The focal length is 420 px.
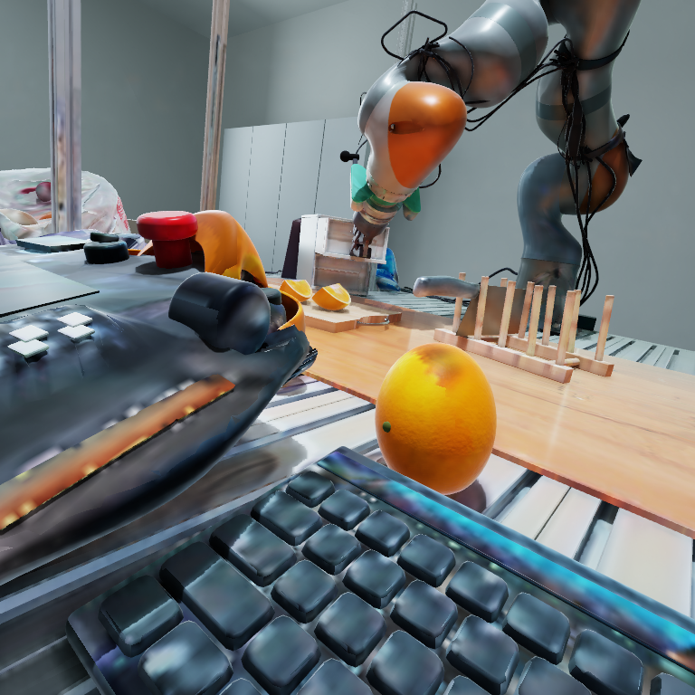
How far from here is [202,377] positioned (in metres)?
0.144

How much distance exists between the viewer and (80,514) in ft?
0.346

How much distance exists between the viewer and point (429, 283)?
531 millimetres

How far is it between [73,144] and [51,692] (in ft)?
2.219

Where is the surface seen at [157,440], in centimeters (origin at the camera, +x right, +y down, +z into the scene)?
(-5.5, 2.7, 12.3)

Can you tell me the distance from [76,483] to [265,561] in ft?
0.217

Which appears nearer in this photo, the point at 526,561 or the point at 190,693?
the point at 190,693

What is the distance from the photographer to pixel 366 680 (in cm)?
11.3

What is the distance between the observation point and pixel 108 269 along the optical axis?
0.706 feet

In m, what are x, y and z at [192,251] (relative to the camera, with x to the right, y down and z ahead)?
(-0.098, -0.061, 0.268)

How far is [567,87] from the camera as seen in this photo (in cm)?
78.0

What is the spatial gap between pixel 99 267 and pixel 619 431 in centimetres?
41.7

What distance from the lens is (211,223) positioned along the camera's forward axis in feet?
0.708

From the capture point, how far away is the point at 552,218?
994 mm

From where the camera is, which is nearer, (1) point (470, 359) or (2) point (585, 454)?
(1) point (470, 359)

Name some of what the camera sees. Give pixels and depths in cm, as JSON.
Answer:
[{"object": "whole orange", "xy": [443, 402], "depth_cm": 20.8}, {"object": "cut orange", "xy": [322, 298], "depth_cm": 68.2}, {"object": "wooden dish rack", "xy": [571, 359], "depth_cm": 59.5}, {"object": "knife", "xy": [466, 328], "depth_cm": 63.5}]

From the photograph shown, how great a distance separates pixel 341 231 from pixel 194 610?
0.945 m
